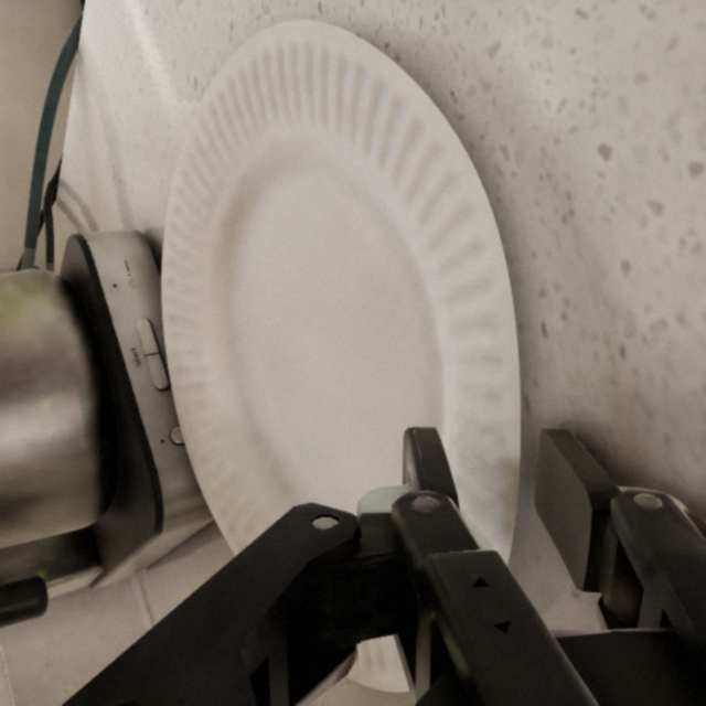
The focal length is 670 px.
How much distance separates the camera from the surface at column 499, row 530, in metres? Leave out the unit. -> 0.162
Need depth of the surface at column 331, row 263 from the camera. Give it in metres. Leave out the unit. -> 0.230
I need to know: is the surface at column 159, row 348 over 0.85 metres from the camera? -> No
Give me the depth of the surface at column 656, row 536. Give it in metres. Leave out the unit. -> 0.108
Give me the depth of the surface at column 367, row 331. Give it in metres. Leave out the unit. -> 0.219
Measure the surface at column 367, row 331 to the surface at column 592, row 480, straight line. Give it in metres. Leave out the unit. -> 0.100
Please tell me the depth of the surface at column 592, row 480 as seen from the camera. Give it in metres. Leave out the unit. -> 0.135
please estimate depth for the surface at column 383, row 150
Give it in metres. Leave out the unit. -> 0.184
